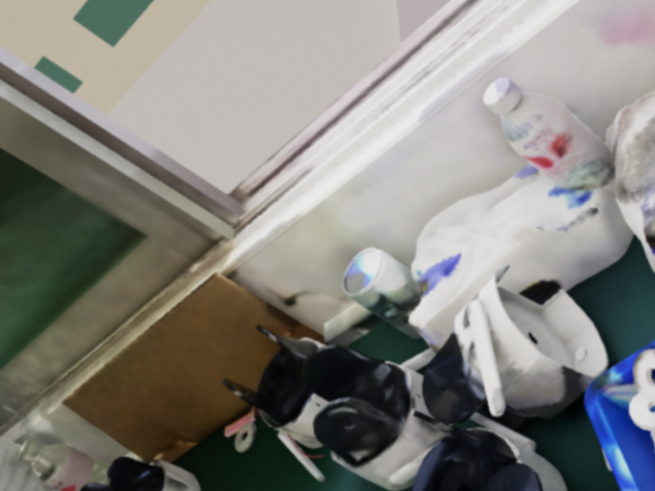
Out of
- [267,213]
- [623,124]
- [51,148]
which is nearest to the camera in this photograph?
[623,124]

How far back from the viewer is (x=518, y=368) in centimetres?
69.3

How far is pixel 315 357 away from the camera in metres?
0.864

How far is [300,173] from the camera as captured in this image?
97.6 centimetres

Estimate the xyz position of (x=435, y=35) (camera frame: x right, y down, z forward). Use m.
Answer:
(0.118, -0.232, 0.906)

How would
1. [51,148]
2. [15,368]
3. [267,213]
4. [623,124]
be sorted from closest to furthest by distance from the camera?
[623,124] → [51,148] → [267,213] → [15,368]

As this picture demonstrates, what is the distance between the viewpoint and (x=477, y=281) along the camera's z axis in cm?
82.3

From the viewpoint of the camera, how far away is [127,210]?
0.990 meters

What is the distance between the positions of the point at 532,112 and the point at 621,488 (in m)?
0.324

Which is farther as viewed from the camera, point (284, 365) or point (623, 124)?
point (284, 365)

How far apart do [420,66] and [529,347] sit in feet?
1.167

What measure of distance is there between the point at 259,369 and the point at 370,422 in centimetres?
34.0

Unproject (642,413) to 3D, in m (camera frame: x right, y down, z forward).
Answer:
(0.232, 0.124, 0.631)

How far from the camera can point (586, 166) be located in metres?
0.778

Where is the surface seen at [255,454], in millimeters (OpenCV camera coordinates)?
(-96, 278, 1103)

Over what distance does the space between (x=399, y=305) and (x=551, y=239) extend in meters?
0.198

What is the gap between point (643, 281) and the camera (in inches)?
30.50

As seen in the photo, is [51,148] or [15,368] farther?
[15,368]

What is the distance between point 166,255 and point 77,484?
1.335ft

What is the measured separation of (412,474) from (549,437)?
0.142m

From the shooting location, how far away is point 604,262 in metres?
0.809

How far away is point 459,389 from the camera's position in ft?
2.456
